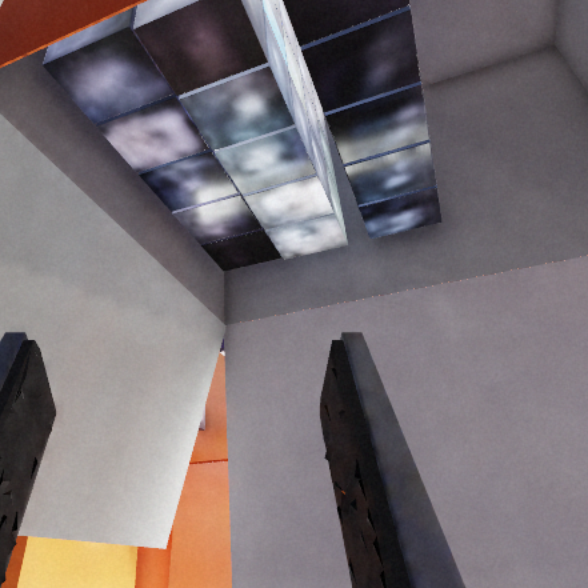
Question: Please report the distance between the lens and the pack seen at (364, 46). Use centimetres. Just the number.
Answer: 18.8

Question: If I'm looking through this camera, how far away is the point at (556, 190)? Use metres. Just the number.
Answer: 0.311

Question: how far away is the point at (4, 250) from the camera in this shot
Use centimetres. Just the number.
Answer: 16.5

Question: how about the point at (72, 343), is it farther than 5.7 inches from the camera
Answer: Yep.

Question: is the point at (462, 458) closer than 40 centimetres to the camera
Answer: Yep.

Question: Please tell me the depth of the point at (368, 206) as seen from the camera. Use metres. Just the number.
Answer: 0.284

